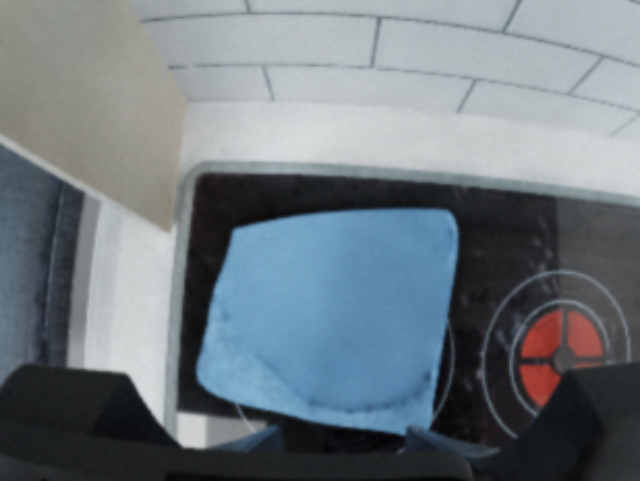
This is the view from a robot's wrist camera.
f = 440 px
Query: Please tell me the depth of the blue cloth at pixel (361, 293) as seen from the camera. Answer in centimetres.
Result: 19.2cm.
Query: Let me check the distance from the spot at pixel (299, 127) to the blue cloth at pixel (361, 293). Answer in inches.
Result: About 3.6in.
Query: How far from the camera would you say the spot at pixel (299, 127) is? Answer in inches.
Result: The depth is 8.7in.
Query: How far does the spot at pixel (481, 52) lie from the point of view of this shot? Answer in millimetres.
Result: I'd say 166mm.
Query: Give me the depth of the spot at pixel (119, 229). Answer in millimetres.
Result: The depth is 213mm.
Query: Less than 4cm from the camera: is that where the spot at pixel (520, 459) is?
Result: no
